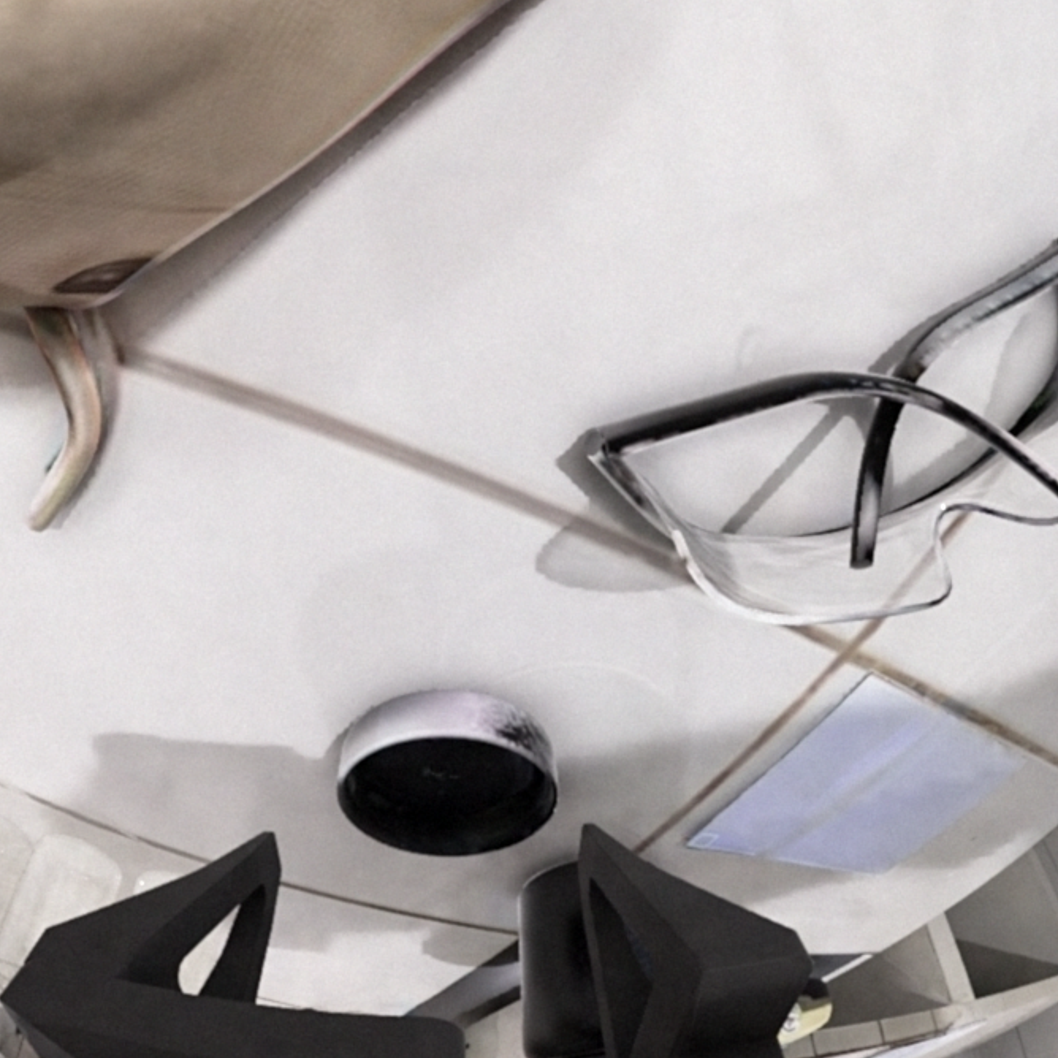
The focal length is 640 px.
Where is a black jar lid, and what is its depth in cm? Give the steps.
Pixel: (445, 740)
Edges: (339, 772), (557, 772)
Apparent size = 557 − 339 = 218 px
Actual size ≈ 6.0 cm
Depth = focal length × actual size ÷ apparent size = 640 × 6.0 ÷ 218 = 17.6 cm
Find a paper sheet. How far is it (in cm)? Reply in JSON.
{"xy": [897, 768], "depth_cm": 20.1}
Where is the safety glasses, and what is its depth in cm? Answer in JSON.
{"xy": [1041, 480], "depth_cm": 8.8}
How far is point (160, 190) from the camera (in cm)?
6.3
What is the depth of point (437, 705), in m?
0.167
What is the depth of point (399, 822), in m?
0.203
